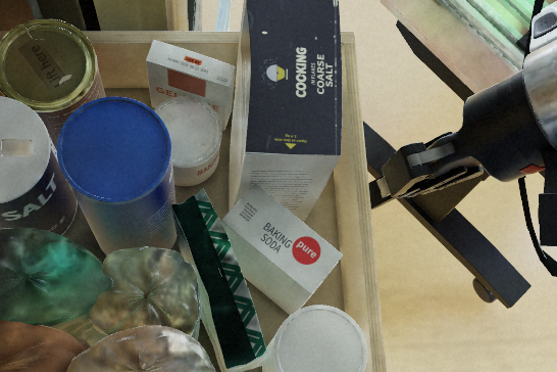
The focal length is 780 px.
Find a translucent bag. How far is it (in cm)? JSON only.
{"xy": [160, 273], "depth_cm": 54.4}
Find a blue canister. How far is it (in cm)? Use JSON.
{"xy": [96, 158], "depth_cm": 51.0}
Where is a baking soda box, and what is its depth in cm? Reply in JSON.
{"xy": [283, 254], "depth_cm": 58.8}
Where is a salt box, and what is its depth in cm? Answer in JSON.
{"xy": [266, 114], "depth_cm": 55.5}
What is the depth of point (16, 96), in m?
0.59
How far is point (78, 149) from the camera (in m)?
0.51
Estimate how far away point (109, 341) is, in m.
0.52
